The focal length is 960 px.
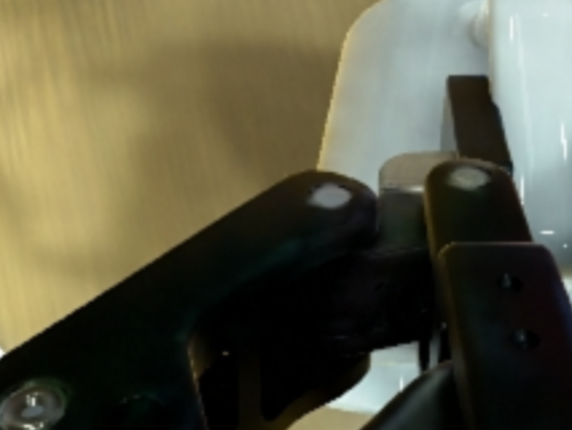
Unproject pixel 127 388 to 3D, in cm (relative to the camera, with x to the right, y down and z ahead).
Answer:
(-1.4, 1.5, 9.0)

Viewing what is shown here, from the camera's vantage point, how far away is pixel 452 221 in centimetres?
11.5

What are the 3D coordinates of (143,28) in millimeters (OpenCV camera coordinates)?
(-49, -64, 326)

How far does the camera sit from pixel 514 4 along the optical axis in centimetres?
15.6

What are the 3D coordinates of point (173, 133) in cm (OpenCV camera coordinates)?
(-3.8, -2.8, 32.3)

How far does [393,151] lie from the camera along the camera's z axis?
0.193 meters

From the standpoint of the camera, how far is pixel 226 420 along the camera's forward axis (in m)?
0.113

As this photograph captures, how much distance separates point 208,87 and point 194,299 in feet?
0.746

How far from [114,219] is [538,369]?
25.1 centimetres

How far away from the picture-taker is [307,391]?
12.4 centimetres

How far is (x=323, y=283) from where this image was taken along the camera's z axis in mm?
121

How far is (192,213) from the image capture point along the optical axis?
1.054 feet

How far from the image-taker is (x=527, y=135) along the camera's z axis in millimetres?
147

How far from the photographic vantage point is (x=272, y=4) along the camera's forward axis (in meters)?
0.322
